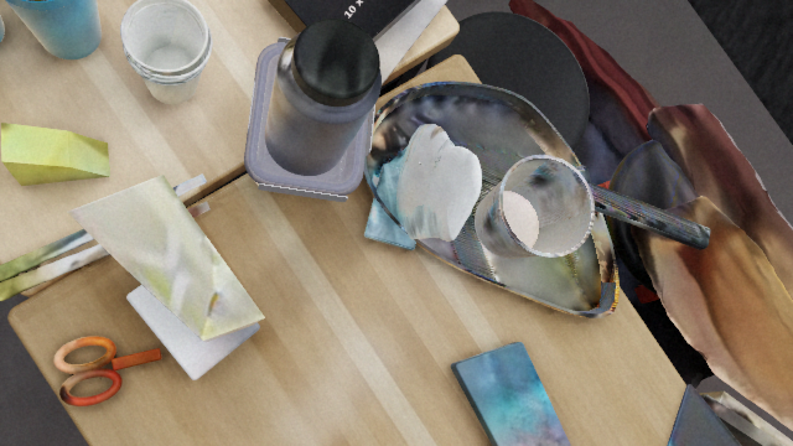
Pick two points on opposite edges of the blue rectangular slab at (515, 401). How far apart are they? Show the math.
Physical size ≈ 8.5 cm
Opposite edges: (478, 419), (544, 389)
Apparent size = √((544 - 478)² + (419 - 389)²) = 72 px
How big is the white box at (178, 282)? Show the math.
Physical size ≈ 13.6 cm
Opposite edges: (115, 193), (218, 338)
Apparent size = √((218 - 115)² + (338 - 193)²) = 178 px
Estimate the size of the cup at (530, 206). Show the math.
Physical size ≈ 13.2 cm
Opposite edges: (478, 206), (594, 206)
Apparent size = 594 - 478 = 116 px
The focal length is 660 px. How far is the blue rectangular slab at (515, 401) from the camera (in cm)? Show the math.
Depth = focal length × physical size / apparent size = 660 × 8.5 / 72 = 77.9 cm
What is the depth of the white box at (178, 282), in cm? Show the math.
Depth = focal length × physical size / apparent size = 660 × 13.6 / 178 = 50.4 cm
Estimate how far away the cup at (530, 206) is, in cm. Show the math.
Depth = focal length × physical size / apparent size = 660 × 13.2 / 116 = 75.1 cm
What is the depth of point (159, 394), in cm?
66.8
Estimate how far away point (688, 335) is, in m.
1.034
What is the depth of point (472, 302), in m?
0.777
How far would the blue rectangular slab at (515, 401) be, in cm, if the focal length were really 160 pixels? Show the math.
Depth = focal length × physical size / apparent size = 160 × 8.5 / 72 = 18.9 cm
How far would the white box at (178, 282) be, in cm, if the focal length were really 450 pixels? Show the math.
Depth = focal length × physical size / apparent size = 450 × 13.6 / 178 = 34.4 cm
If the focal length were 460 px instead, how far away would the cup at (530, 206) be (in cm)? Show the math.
Depth = focal length × physical size / apparent size = 460 × 13.2 / 116 = 52.3 cm
